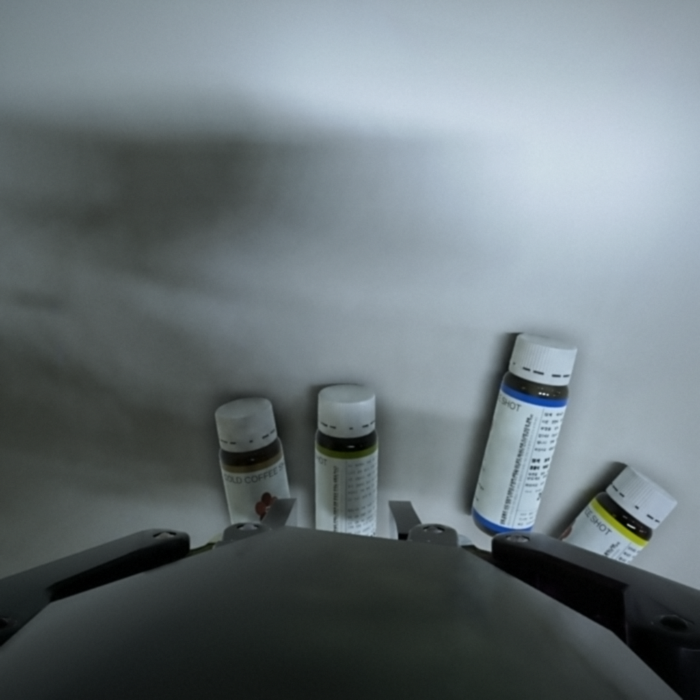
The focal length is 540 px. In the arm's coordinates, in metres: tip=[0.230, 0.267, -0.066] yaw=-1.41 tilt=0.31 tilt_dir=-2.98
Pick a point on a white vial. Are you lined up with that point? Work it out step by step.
White vial: pixel (516, 413)
Going straight down, the gripper lands at: (343, 487)
Offset right in the image: about 0.062 m
Offset up in the image: about 0.028 m
Image right, in the arm's axes = (cos(yaw), sin(yaw)) = (cos(-1.41), sin(-1.41)) = (0.160, -0.987)
Image up, in the arm's axes = (-sin(yaw), cos(yaw)) = (0.987, 0.160)
Move = offset right * image right + offset up * image up = 0.062 * (0.160, -0.987) + 0.028 * (0.987, 0.160) = (0.038, -0.057) m
New position = tip + move = (0.230, 0.267) + (0.038, -0.057) = (0.268, 0.210) m
Length of the move = sqrt(0.038^2 + (-0.057)^2) = 0.069 m
Lined up (within 0.02 m)? 0.069 >= 0.02, so no
